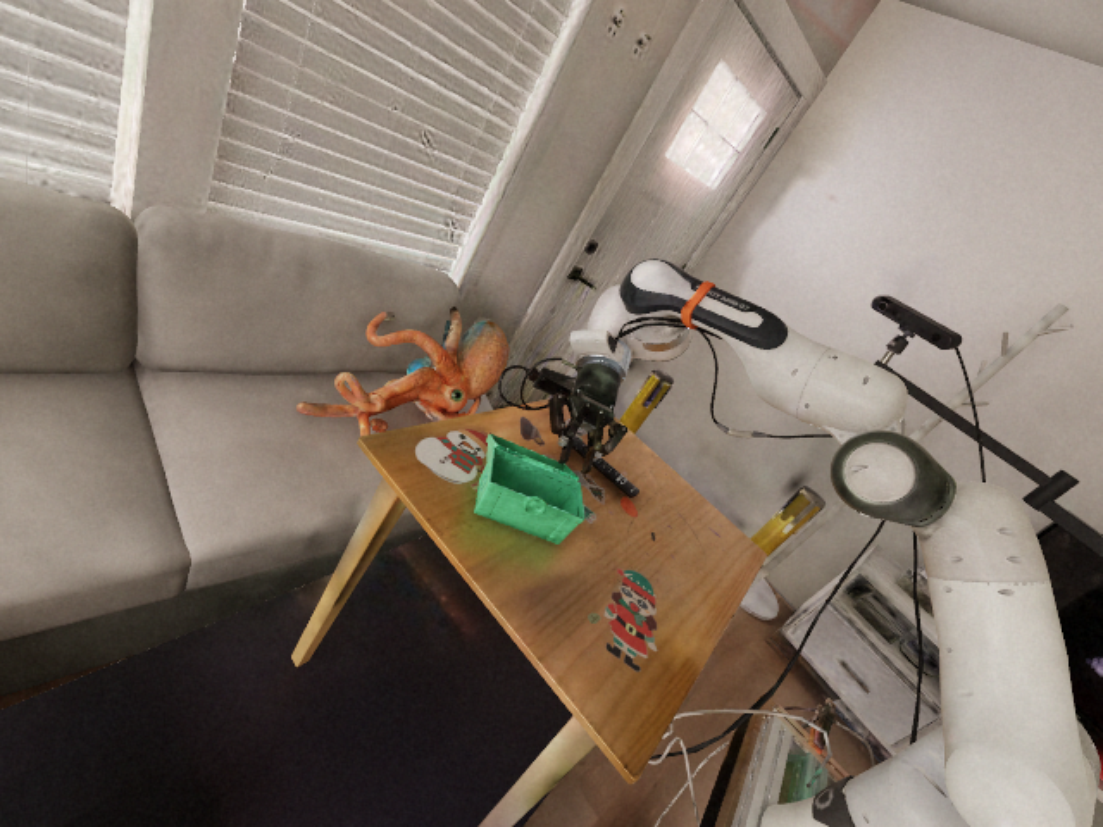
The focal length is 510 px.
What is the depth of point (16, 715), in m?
0.688
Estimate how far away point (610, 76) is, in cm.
174.9
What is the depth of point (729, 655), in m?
2.174
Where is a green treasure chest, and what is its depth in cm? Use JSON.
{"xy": [555, 517], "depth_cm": 66.9}
